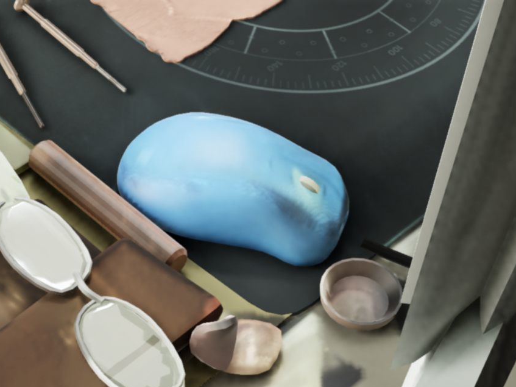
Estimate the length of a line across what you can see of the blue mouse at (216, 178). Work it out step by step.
Physical size ≈ 12.1 cm
Opposite edges: (123, 154), (348, 213)
Size in the image = sqrt((348 - 123)^2 + (213 - 154)^2) = 233 px
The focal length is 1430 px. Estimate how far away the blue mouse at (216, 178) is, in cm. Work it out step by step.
Depth = focal length * physical size / size in the image = 1430 * 12.1 / 233 = 74.3 cm
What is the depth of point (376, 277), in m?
0.73
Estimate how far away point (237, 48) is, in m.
0.84
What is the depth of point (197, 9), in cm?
85.6
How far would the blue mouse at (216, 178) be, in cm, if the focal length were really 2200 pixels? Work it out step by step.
Depth = focal length * physical size / size in the image = 2200 * 12.1 / 233 = 114.2 cm
